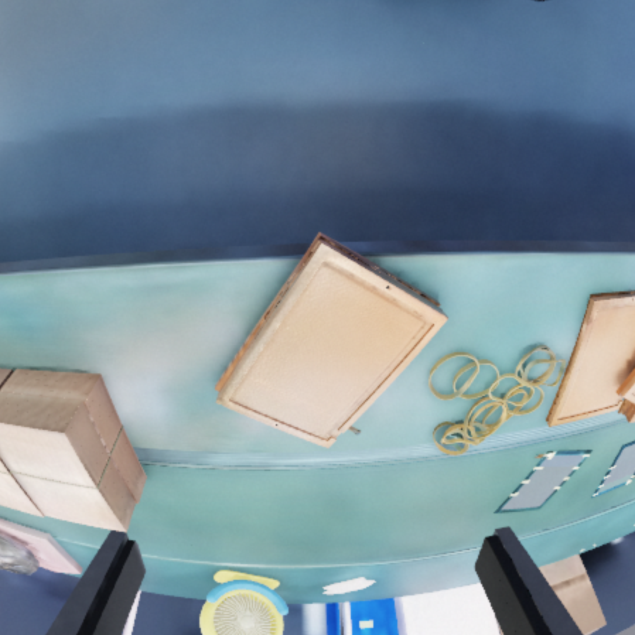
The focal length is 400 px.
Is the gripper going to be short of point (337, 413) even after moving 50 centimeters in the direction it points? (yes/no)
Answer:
No.
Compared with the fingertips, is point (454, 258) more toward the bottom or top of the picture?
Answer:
Point (454, 258) is nearer the top of the picture than the fingertips.
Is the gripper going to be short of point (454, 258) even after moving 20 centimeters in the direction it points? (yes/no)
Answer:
Yes.
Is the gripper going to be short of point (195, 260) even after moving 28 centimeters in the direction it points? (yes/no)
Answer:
Yes.
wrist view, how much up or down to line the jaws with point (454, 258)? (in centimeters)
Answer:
Looks like 2.8 centimeters up.
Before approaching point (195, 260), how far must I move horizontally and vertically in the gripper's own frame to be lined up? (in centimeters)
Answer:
Go 12.2 centimeters left and 2.4 centimeters up.
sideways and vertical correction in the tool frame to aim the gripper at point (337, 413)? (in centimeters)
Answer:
You'd move 4.4 centimeters right and 17.5 centimeters down.
